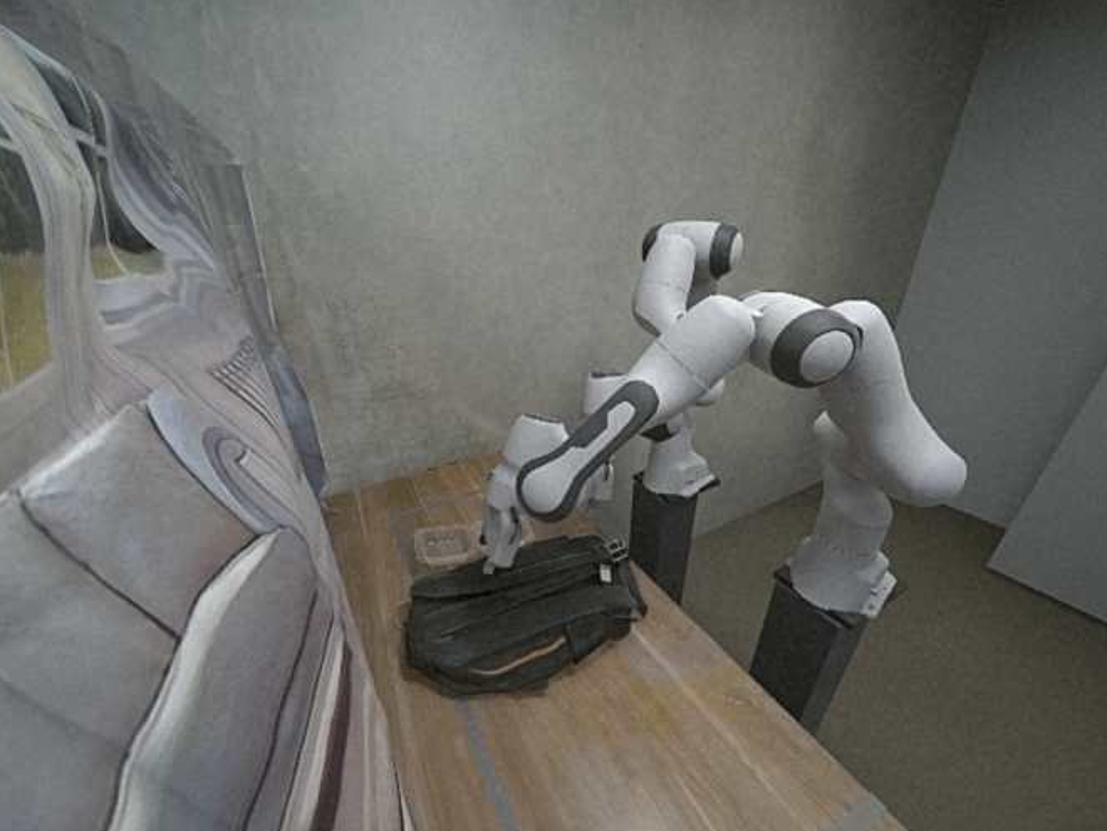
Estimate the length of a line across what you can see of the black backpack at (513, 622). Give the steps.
True size ≈ 48.3 cm
Opposite edges: (404, 658), (637, 583)
Size in pixels = √((637 − 404)² + (658 − 583)²) = 245 px
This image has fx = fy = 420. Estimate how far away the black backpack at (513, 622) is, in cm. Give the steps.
Depth = focal length × true size / size in pixels = 420 × 48.3 / 245 = 82.8 cm
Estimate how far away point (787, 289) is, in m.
1.97
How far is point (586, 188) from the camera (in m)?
1.34
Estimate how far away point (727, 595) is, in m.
2.01
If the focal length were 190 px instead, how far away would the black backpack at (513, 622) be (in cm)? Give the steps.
Depth = focal length × true size / size in pixels = 190 × 48.3 / 245 = 37.5 cm
